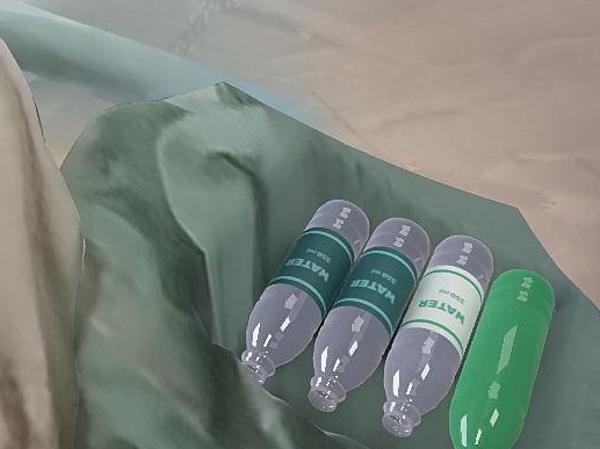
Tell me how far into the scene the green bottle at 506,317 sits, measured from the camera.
64.6 centimeters.

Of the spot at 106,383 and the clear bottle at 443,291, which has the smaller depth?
The spot at 106,383.

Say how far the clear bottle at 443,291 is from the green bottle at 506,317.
5.1 centimeters.

